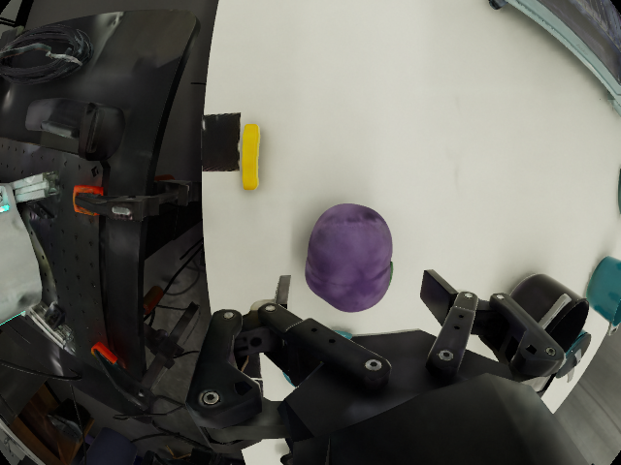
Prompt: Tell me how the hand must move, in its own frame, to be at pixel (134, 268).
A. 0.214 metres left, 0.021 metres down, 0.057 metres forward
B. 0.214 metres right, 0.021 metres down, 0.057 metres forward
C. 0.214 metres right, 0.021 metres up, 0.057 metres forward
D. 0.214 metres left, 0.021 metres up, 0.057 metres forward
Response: A

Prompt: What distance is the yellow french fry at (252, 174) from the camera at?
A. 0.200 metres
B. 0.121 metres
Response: A

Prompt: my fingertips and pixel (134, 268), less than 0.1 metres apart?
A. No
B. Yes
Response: A

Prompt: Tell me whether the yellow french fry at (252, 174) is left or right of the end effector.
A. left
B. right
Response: A

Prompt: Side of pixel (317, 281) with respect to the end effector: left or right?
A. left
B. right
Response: A

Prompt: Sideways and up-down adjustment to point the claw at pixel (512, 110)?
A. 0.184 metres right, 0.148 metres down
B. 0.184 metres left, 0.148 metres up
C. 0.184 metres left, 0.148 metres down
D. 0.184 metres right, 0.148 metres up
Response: D

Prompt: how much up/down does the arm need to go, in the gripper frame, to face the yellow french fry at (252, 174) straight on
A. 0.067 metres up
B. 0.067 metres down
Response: A

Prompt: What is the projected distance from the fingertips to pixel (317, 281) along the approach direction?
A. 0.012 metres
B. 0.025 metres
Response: A

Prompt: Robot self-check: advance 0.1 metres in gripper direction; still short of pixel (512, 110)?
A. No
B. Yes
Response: A

